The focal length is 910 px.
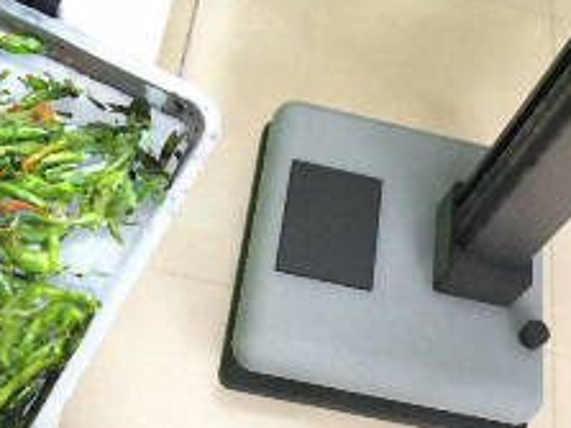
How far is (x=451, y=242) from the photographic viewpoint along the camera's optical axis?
133.2 cm

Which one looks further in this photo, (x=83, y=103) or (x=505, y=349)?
(x=505, y=349)

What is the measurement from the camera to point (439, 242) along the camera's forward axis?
4.558 feet

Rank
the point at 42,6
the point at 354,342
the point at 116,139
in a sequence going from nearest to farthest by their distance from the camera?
the point at 116,139 → the point at 42,6 → the point at 354,342

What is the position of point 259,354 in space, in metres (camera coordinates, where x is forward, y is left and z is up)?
(1.285, 0.036, -0.199)

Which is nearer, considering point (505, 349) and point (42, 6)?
point (42, 6)

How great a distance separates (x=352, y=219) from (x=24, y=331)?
857 millimetres

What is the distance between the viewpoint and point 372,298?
1350 mm

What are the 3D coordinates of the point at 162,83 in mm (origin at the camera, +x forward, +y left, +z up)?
(712, 95, 101)

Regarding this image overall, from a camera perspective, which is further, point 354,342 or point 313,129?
point 313,129

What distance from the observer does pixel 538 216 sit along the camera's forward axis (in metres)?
1.210

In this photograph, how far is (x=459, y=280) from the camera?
52.36 inches

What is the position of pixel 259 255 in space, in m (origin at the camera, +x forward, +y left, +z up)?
(1.358, 0.038, -0.061)

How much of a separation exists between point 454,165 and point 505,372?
0.358 meters

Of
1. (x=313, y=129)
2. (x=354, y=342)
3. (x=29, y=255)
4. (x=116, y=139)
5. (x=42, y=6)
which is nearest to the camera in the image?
(x=29, y=255)

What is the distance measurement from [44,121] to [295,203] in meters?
0.758

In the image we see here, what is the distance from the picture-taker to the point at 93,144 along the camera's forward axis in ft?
2.211

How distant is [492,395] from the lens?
132.0cm

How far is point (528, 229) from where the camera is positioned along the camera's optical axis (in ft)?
4.070

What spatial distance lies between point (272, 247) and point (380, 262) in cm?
16.6

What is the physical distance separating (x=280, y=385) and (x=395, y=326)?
192 millimetres

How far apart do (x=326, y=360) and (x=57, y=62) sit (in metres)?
0.695

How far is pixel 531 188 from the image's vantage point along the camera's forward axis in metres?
1.157
